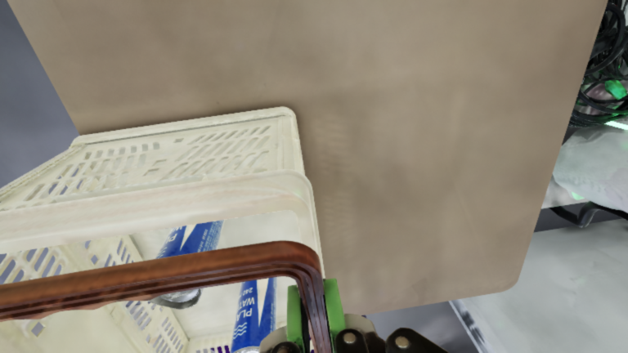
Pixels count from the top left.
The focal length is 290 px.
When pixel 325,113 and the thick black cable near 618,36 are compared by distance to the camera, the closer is pixel 325,113.
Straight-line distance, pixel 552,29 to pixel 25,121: 64.1 inches.
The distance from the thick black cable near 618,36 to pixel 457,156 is 12.1 inches.
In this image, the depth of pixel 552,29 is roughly 12.5 inches.
